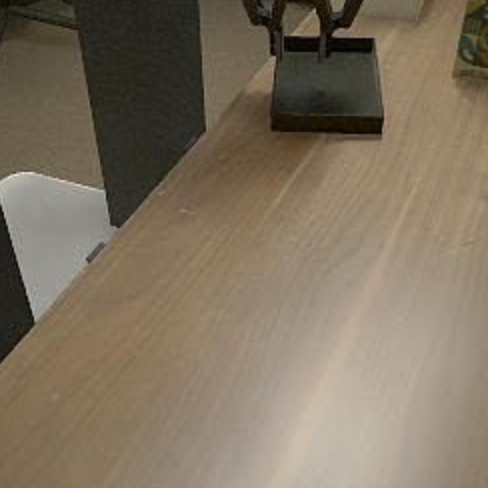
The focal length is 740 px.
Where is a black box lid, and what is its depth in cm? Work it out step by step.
Pixel: (339, 105)
Edges: (272, 85), (379, 85)
Size in the image = 379 − 272 = 107 px
Actual size ≈ 11.7 cm
Distance = focal length × actual size / size in the image = 740 × 11.7 / 107 = 80.9 cm
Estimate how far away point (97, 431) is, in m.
0.499
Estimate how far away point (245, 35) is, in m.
2.745
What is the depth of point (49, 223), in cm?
142.1
